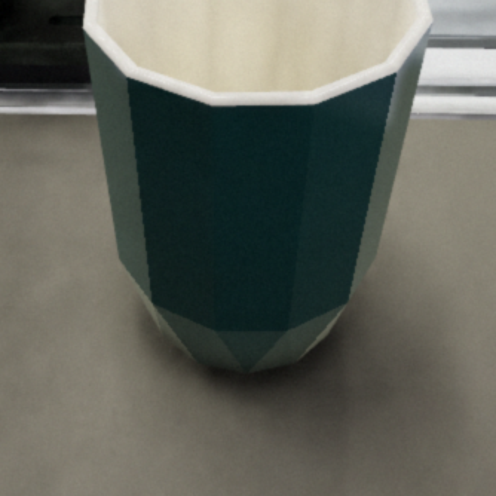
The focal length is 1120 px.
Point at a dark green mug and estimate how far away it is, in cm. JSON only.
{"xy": [257, 69], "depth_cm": 32.9}
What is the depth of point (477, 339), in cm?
33.2
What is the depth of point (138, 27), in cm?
30.4
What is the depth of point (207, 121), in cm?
24.6
